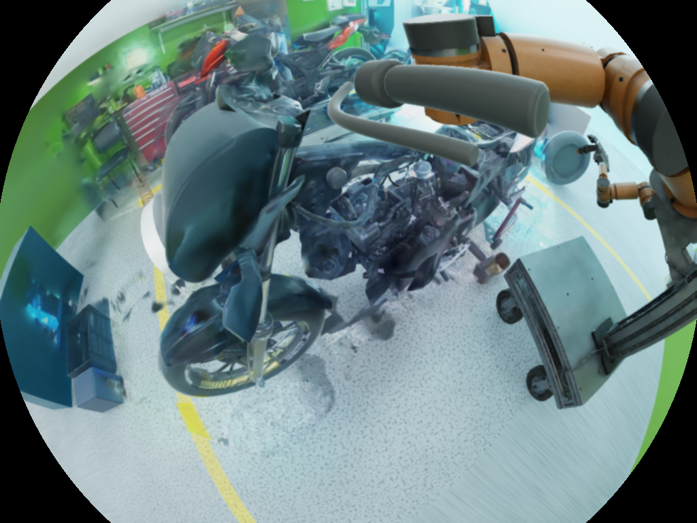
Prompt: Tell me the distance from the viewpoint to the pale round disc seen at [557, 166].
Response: 1.500 m.

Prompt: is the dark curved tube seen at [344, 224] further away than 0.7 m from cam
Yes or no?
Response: No.

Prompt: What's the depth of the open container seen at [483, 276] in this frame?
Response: 1.087 m.

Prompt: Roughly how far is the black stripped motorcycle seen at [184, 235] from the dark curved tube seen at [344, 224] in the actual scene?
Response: 0.255 m.

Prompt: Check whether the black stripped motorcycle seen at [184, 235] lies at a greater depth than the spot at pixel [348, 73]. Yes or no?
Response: No.

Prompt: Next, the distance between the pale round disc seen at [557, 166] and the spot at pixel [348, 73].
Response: 2.051 m.

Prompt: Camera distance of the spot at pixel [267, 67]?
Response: 0.286 m.

